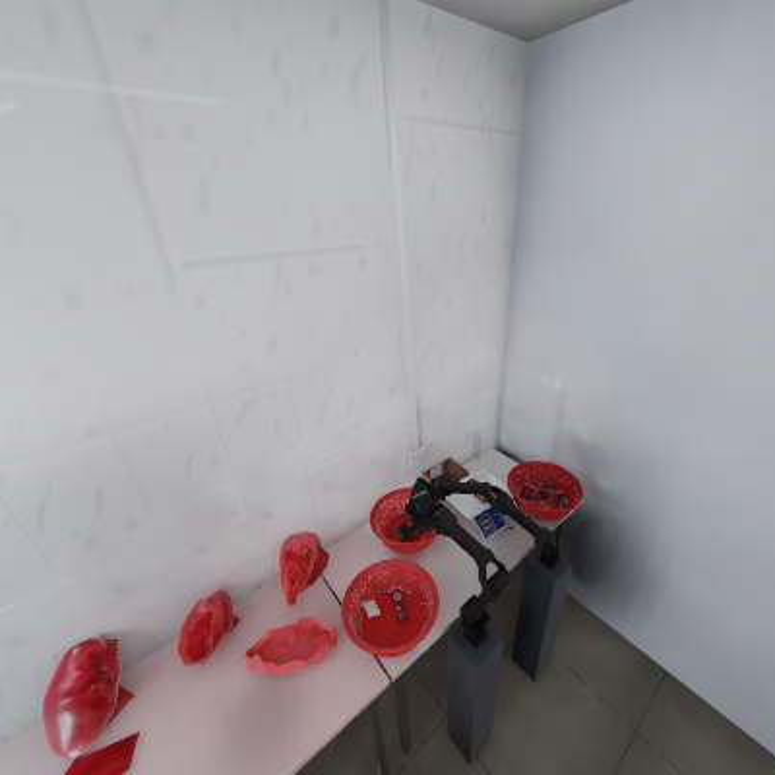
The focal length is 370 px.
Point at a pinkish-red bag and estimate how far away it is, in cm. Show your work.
Position in the image: (264, 657)
Edge pixels: (283, 625), (298, 669)
Apparent span = sqrt((298 - 283)**2 + (669 - 625)**2) = 46 px
Real span ~ 15.0 cm
Depth = focal length * real span / apparent span = 370 * 15.0 / 46 = 120.7 cm
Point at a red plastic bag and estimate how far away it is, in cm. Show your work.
Position in the image: (82, 702)
Edge pixels: (54, 671), (112, 719)
Apparent span = sqrt((112 - 54)**2 + (719 - 671)**2) = 75 px
Real span ~ 22.0 cm
Depth = focal length * real span / apparent span = 370 * 22.0 / 75 = 108.5 cm
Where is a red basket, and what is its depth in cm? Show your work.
Position in the image: (549, 469)
Edge pixels: (509, 491), (582, 491)
Apparent span = 582 - 509 = 73 px
Real span ~ 35.8 cm
Depth = focal length * real span / apparent span = 370 * 35.8 / 73 = 181.5 cm
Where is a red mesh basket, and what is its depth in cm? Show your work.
Position in the image: (425, 603)
Edge pixels: (358, 575), (422, 639)
Apparent span = sqrt((422 - 358)**2 + (639 - 575)**2) = 91 px
Real span ~ 33.6 cm
Depth = focal length * real span / apparent span = 370 * 33.6 / 91 = 136.6 cm
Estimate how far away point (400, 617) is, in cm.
136.2
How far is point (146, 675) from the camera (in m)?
1.222
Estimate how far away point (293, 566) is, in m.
1.424
